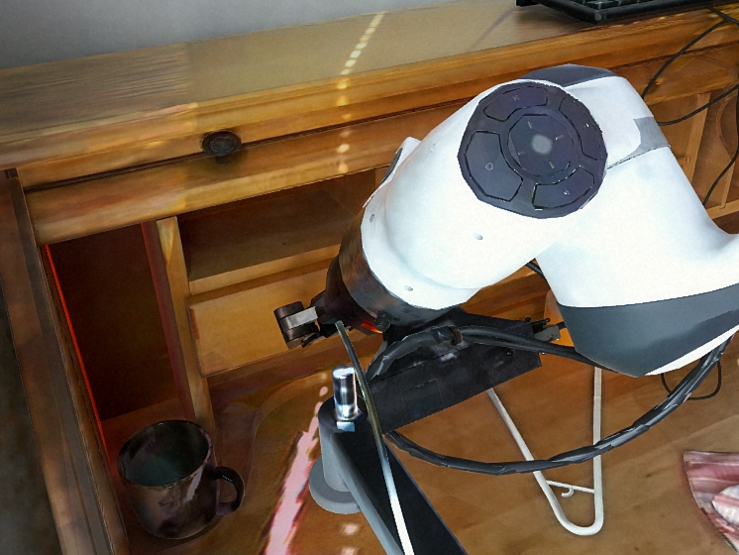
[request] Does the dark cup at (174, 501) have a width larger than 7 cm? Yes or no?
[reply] yes
